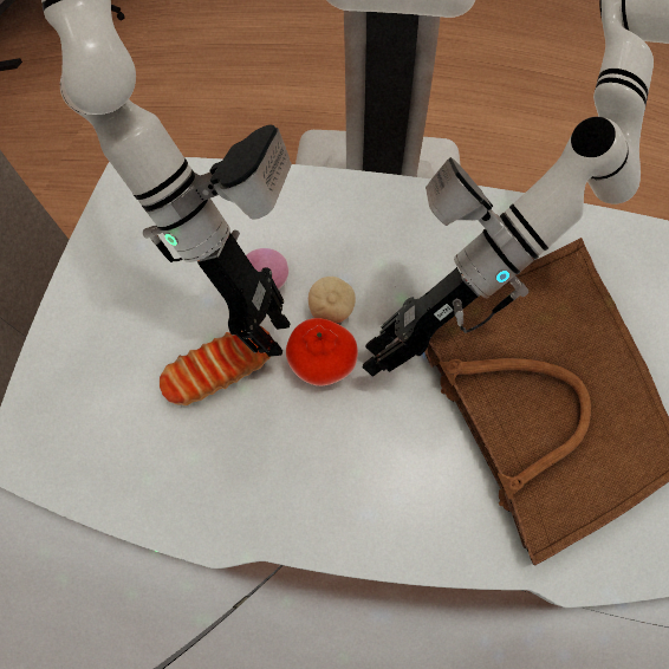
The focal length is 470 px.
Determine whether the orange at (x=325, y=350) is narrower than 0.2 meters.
Yes.
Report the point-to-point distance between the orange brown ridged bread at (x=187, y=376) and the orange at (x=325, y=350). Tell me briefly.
They're about 0.173 meters apart.
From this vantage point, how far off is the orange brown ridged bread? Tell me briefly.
Looks like 0.549 meters.
